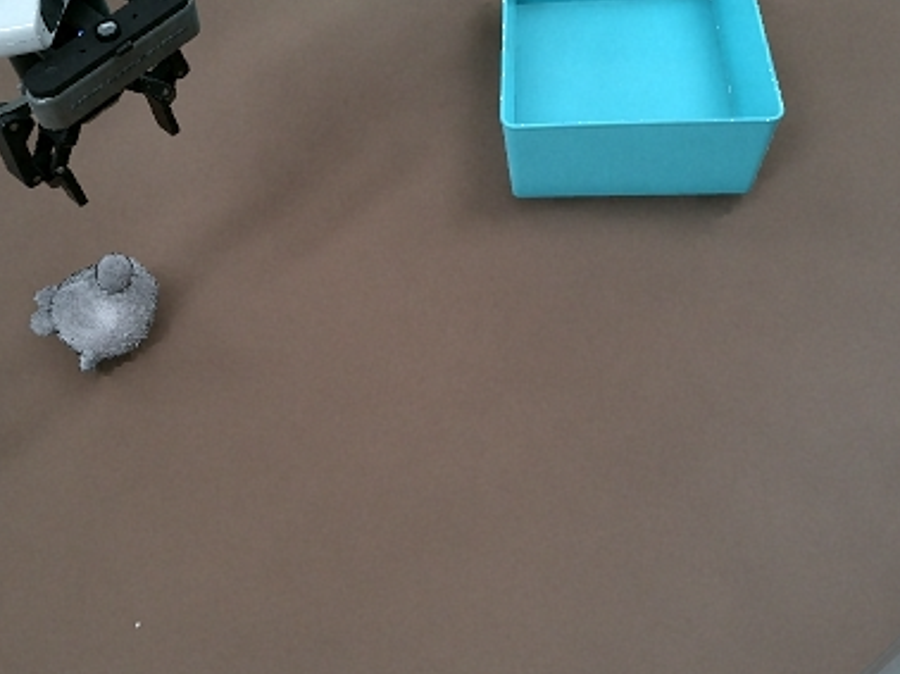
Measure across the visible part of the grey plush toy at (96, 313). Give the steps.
Real span ≈ 9.4 cm
Edges: (58, 335), (154, 282)
Span in pixels = √((154 − 58)² + (335 − 282)²) = 110 px
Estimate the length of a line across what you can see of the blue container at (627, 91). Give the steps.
Real span ≈ 25.2 cm
Edges: (502, 61), (768, 49)
Span in pixels = √((768 − 502)² + (61 − 49)²) = 266 px
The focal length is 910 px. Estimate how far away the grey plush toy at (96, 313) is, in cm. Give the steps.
Distance = focal length × real span ÷ span in pixels = 910 × 9.4 ÷ 110 = 77.8 cm
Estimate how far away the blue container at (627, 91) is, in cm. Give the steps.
Distance = focal length × real span ÷ span in pixels = 910 × 25.2 ÷ 266 = 86.2 cm
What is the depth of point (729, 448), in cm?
70.8
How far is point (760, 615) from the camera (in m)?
0.631
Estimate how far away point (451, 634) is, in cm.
64.9
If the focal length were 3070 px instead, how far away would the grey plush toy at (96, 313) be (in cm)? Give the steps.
Distance = focal length × real span ÷ span in pixels = 3070 × 9.4 ÷ 110 = 262.3 cm
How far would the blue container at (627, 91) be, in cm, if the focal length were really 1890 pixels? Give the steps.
Distance = focal length × real span ÷ span in pixels = 1890 × 25.2 ÷ 266 = 179.1 cm
